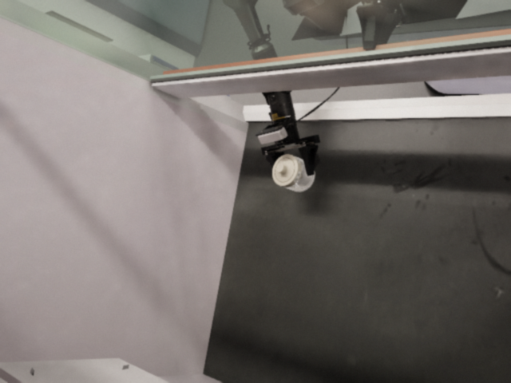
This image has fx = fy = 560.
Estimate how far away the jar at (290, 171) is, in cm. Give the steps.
Real span ≈ 10.3 cm
Opposite edges: (274, 166), (313, 180)
Span in the image = √((313 − 274)² + (180 − 166)²) = 41 px
Distance = focal length × real span / span in the image = 560 × 10.3 / 41 = 140.7 cm
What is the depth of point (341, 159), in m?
1.38
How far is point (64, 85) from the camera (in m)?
1.19
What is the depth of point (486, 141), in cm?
115.3
